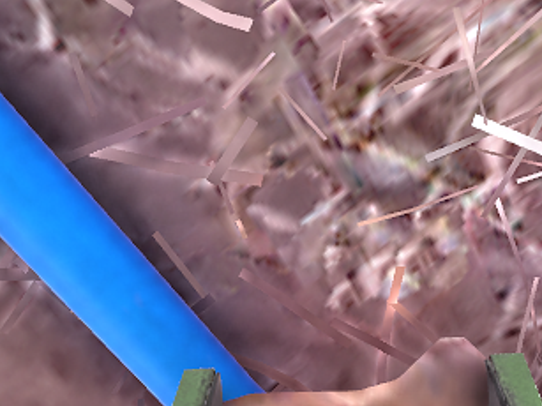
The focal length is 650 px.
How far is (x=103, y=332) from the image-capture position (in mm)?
205

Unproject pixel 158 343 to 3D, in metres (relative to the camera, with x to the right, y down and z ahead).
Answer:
(-0.034, 0.043, 0.205)

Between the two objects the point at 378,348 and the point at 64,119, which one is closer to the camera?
the point at 64,119

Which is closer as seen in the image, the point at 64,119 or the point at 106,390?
the point at 64,119

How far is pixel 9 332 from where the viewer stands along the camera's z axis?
0.772 feet

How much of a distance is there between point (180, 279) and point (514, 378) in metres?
0.127

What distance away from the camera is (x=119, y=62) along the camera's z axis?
20.6cm

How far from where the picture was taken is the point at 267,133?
212 mm

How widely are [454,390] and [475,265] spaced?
0.318ft

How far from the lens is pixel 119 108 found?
210mm

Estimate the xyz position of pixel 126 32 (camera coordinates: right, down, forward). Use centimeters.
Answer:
(-4.2, -5.1, 20.3)

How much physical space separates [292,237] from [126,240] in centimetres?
5.4

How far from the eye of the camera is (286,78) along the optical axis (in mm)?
207

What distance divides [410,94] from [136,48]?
0.085m

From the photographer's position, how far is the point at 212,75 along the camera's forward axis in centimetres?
20.6

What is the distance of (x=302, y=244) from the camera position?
0.735 ft

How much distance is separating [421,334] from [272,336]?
5.5 centimetres

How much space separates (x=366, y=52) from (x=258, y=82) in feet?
0.114

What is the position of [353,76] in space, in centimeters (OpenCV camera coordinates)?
(2.6, -4.0, 20.5)

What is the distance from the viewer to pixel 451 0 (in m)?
0.191
